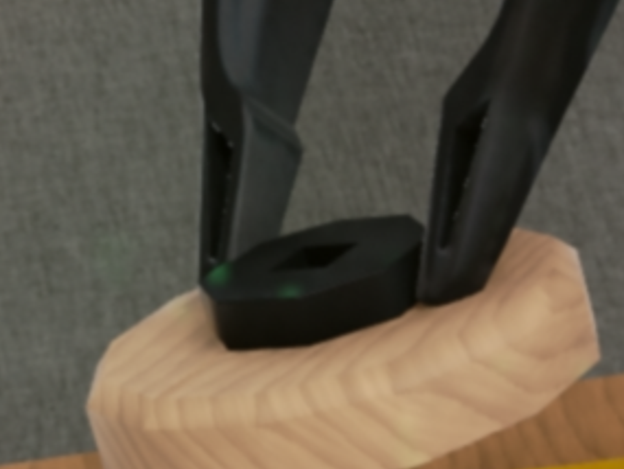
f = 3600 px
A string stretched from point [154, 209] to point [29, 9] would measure 7.2 cm.
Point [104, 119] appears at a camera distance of 81.2 cm.
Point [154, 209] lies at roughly 79.2 cm from the camera.
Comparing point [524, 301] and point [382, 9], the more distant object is point [382, 9].
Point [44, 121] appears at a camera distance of 81.1 cm.
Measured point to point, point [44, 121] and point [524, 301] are 36.9 cm apart.
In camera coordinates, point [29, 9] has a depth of 83.7 cm.
